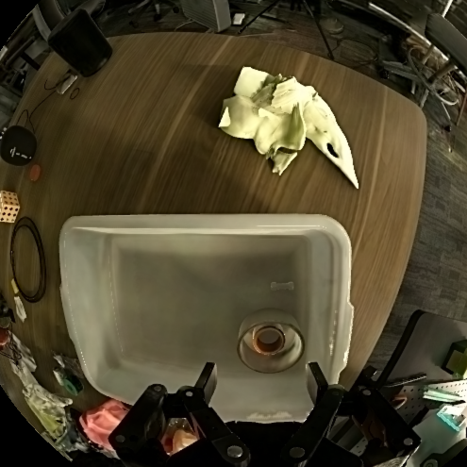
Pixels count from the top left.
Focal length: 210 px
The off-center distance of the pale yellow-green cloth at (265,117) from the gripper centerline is 0.7cm to the right.
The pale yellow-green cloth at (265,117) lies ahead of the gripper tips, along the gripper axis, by 8.9cm.
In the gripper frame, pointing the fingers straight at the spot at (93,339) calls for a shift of 25.0cm to the left and 5.2cm down.
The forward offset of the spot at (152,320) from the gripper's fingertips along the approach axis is 13.6cm.
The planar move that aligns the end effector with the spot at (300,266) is 5.5cm to the right and 6.9cm up.
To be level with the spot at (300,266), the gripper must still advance 13.5cm.
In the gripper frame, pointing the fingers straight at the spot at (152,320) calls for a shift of 17.0cm to the left and 2.5cm down.
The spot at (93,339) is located 26.6cm from the end effector's fingertips.
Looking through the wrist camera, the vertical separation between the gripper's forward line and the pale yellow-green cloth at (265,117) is 26.7cm up.
